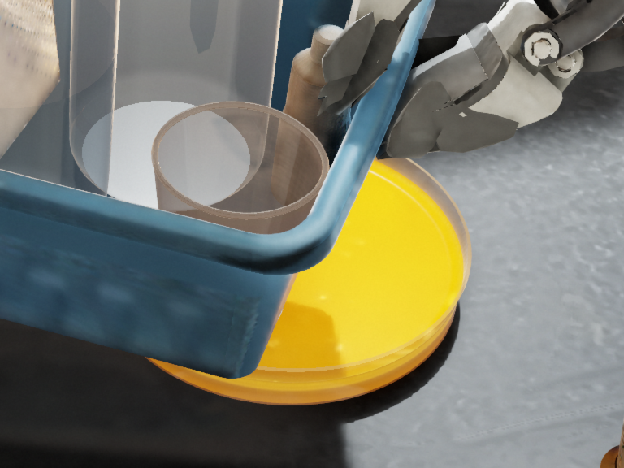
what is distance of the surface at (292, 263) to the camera 649 mm
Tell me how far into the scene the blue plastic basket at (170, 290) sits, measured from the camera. 680 mm
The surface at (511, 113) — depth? 668 mm
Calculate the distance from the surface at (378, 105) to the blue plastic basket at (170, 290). 72 mm
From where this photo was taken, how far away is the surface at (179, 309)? 685 mm
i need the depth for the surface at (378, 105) 687 mm
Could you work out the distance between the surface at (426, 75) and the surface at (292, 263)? 79 mm
